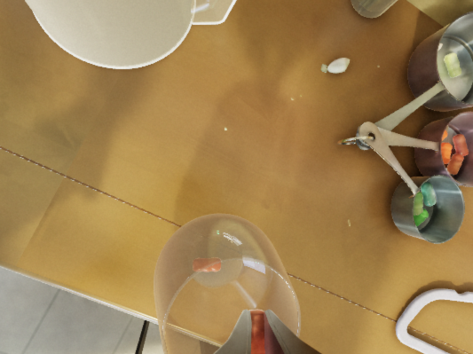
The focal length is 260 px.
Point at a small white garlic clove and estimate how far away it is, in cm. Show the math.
Position in the image: (344, 63)
Endpoints: (322, 65), (347, 65)
Size in the image = 347 - 322 = 25 px
Actual size ≈ 2.5 cm
Depth = focal length × actual size / size in the image = 260 × 2.5 / 25 = 26.0 cm
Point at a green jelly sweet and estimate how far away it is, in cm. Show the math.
Position in the image: (453, 63)
Endpoints: (449, 54), (456, 76)
Size in the image = √((456 - 449)² + (76 - 54)²) = 23 px
Actual size ≈ 2.3 cm
Depth = focal length × actual size / size in the image = 260 × 2.3 / 23 = 26.0 cm
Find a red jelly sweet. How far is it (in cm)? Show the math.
Position in the image: (461, 144)
Endpoints: (457, 134), (463, 156)
Size in the image = √((463 - 457)² + (156 - 134)²) = 23 px
Actual size ≈ 2.4 cm
Depth = focal length × actual size / size in the image = 260 × 2.4 / 23 = 27.1 cm
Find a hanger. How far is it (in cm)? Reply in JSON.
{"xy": [426, 349], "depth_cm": 27.0}
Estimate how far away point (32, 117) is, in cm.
20.7
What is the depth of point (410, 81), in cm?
26.9
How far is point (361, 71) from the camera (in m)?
0.264
